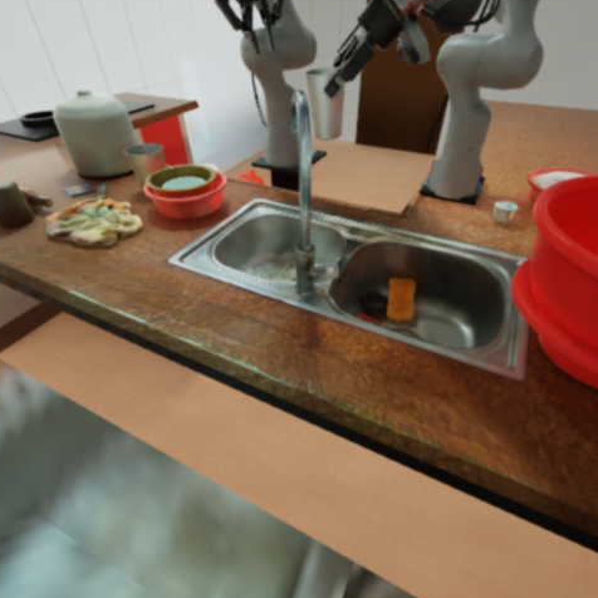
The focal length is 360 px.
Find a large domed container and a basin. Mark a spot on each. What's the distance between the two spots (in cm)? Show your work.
Large domed container: at (82, 126), depth ≈ 111.8 cm
Basin: at (163, 175), depth ≈ 106.9 cm
Offset in the image plane ≈ 32.8 cm
Depth offset = 111.8 - 106.9 = 4.9 cm
Straight-line distance = √(offset in the image plane² + depth offset²) = √(32.8² + 4.9²) = 33.2 cm
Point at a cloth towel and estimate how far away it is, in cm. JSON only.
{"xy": [97, 229], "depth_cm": 92.0}
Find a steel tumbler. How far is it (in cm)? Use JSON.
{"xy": [332, 127], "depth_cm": 74.0}
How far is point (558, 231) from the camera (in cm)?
46.7
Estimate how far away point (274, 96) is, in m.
1.15
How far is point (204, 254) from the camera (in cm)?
90.6
